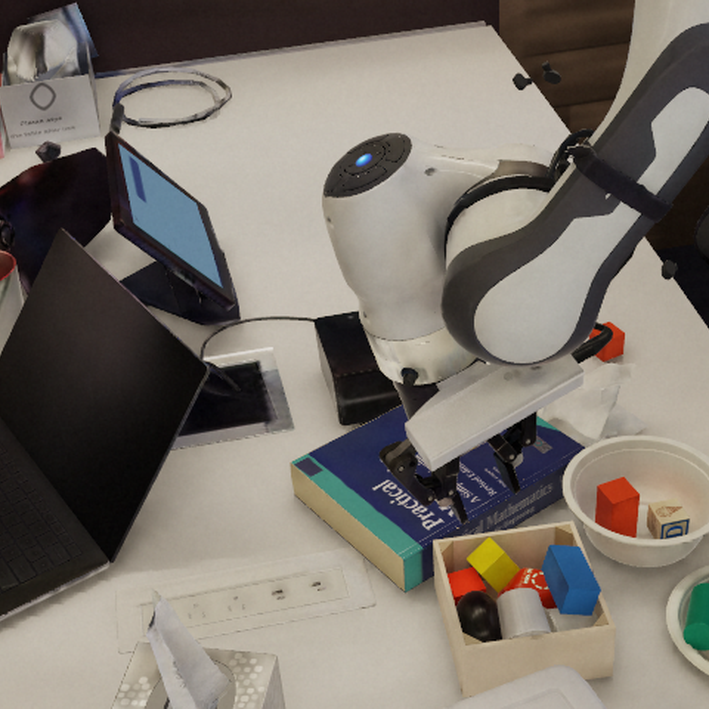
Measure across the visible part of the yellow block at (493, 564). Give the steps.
Physical size: about 4.0 cm
Endpoints: (477, 548), (509, 581)
Size in the image = sqrt((509 - 477)^2 + (581 - 548)^2) = 46 px
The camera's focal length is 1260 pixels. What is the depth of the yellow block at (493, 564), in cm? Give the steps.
Depth = focal length * physical size / size in the image = 1260 * 4.0 / 46 = 109.6 cm
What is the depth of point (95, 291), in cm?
134.0
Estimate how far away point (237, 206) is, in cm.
181.3
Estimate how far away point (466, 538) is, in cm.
114.9
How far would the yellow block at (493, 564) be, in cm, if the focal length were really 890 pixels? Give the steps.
Depth = focal length * physical size / size in the image = 890 * 4.0 / 46 = 77.4 cm
